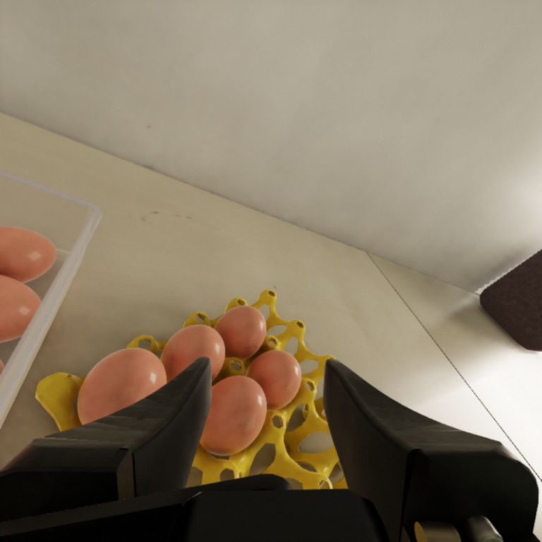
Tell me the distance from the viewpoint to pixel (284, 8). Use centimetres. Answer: That's 33.4 centimetres.
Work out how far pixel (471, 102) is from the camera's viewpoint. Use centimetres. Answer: Depth: 50.0 centimetres.
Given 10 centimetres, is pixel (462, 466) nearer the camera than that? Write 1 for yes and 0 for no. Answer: 1
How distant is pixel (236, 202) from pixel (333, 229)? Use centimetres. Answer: 25.8 centimetres
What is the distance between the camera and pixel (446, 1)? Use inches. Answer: Close to 14.8 inches.
